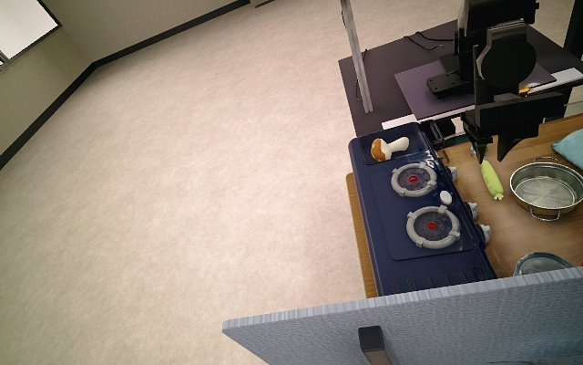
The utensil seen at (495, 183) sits 56.3 centimetres from the camera.
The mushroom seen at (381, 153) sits 66.8 centimetres from the camera.
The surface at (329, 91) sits 230.0 centimetres from the camera.
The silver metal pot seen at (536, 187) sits 54.9 centimetres from the camera.
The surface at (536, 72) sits 73.0 centimetres from the camera.
